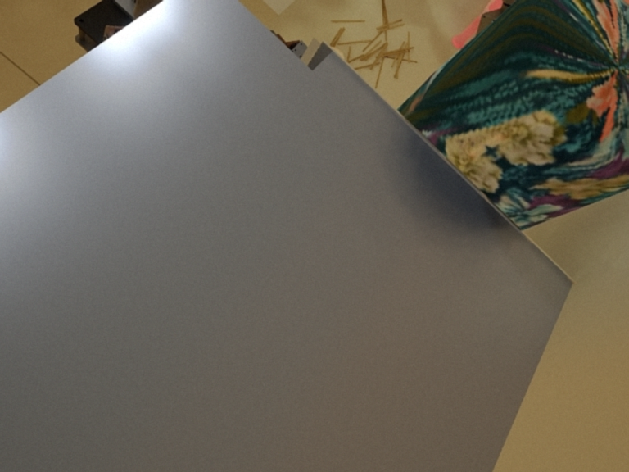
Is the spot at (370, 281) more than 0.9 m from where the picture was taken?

no

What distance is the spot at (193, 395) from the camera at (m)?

0.442

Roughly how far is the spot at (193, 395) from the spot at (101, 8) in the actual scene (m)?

1.584

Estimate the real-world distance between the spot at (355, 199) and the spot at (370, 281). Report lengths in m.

0.094

